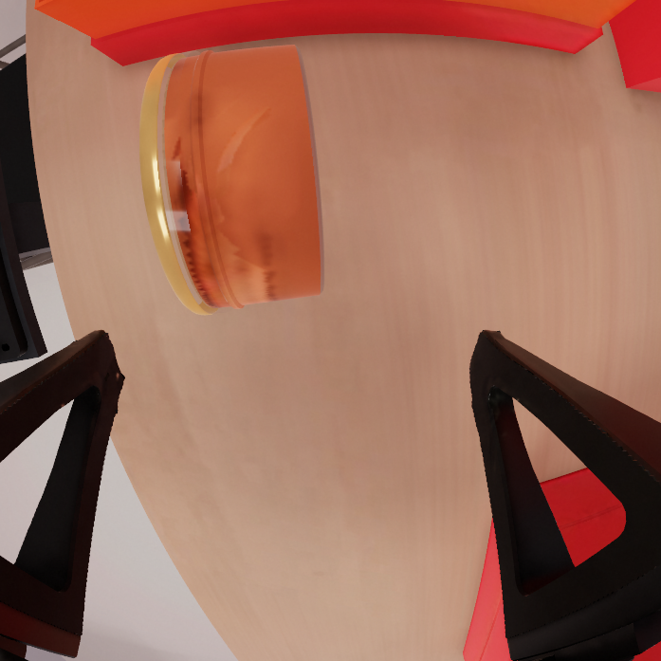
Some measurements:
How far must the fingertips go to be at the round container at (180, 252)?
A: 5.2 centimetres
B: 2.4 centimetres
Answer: A
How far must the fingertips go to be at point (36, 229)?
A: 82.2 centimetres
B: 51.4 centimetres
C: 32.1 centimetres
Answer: C
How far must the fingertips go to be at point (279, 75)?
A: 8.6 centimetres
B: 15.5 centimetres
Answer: A
